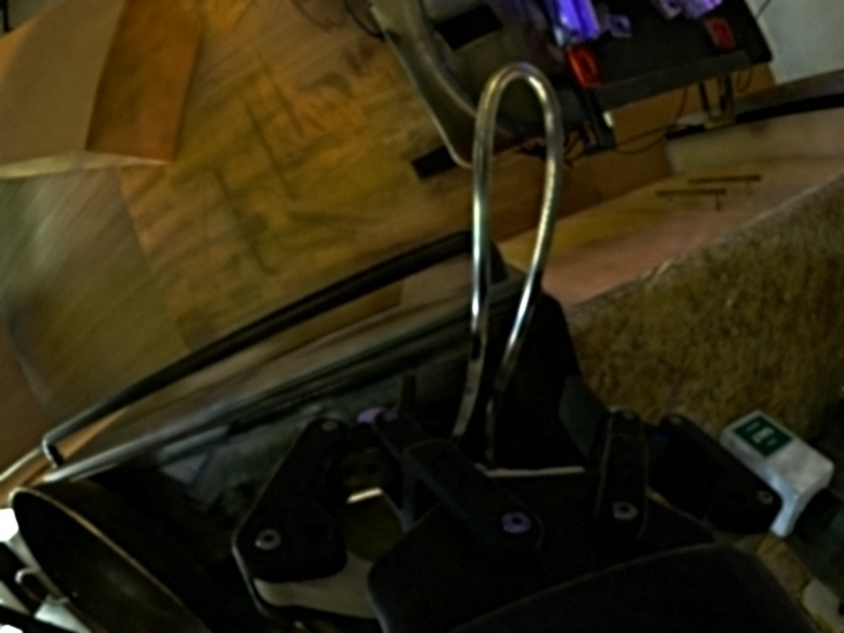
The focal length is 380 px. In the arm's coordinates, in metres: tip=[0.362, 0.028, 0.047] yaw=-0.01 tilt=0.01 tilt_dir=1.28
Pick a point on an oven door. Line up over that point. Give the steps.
Oven door: at (425, 289)
Where the gripper would land: (461, 318)
Offset right in the picture ≈ -0.025 m
Offset up in the picture ≈ -0.003 m
Picture right, in the arm's axes = (cos(yaw), sin(yaw)) = (cos(-0.01), sin(-0.01)) = (1.000, -0.010)
Picture up, in the arm's axes = (-sin(yaw), cos(yaw)) = (0.010, 1.000)
Move = offset right × picture right + offset up × picture up = -0.025 × (1.000, -0.010) + (-0.003) × (0.010, 1.000) = (-0.025, -0.003) m
Target = tip + move = (0.362, 0.028) + (-0.025, -0.003) = (0.337, 0.025) m
Length of the move = √((-0.025)² + (-0.003)²) = 0.025 m
Lined up before moving (within 0.02 m)? 0.025 ≥ 0.02, so no
